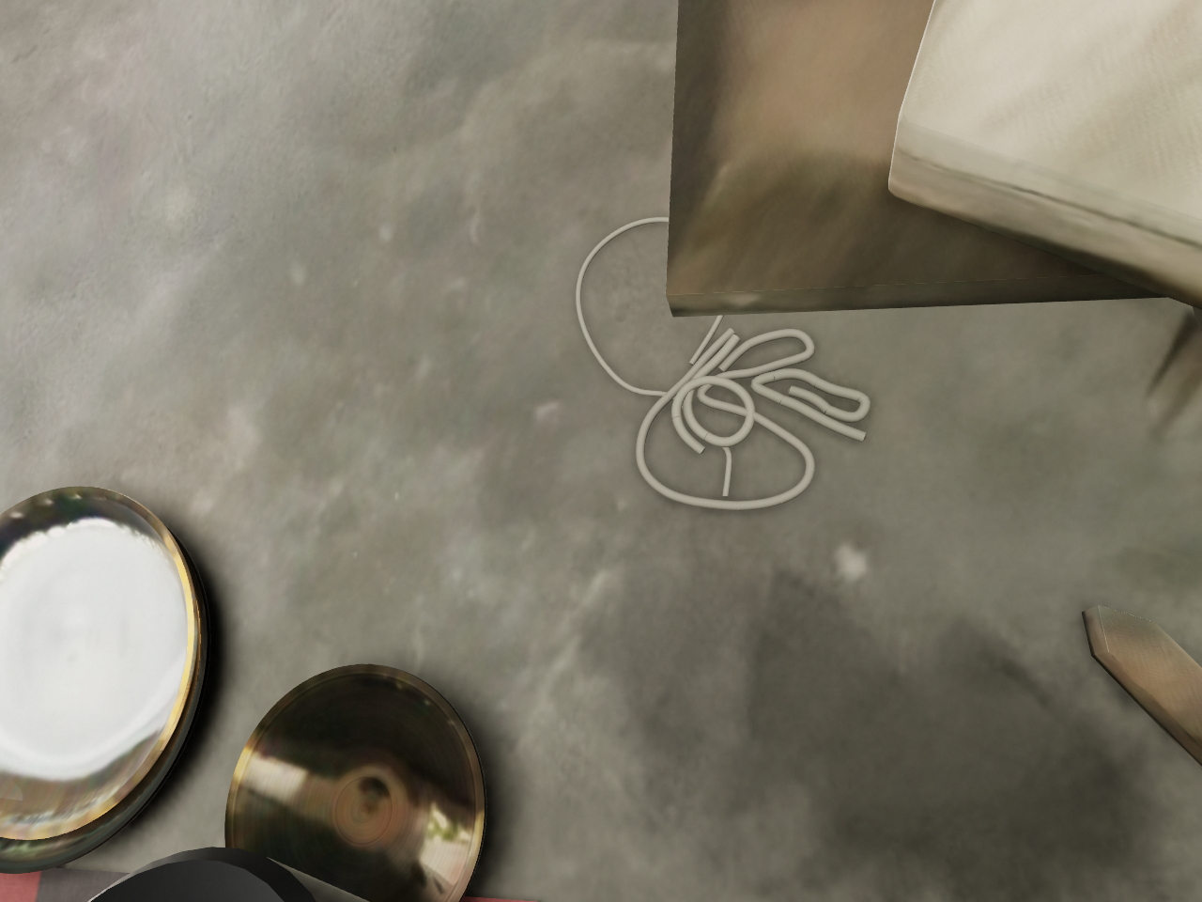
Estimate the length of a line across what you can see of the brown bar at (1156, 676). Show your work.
True size ≈ 5.1 cm
Edges: (1133, 699), (1184, 650)
Apparent size = √((1184 - 1133)² + (699 - 650)²) = 71 px
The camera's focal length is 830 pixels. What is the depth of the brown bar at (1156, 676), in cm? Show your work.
Depth = focal length × true size / apparent size = 830 × 5.1 / 71 = 59.6 cm
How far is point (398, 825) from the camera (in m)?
0.644
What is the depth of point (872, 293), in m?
0.414
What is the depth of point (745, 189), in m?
0.438
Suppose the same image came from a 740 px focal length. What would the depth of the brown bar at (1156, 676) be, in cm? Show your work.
Depth = focal length × true size / apparent size = 740 × 5.1 / 71 = 53.2 cm
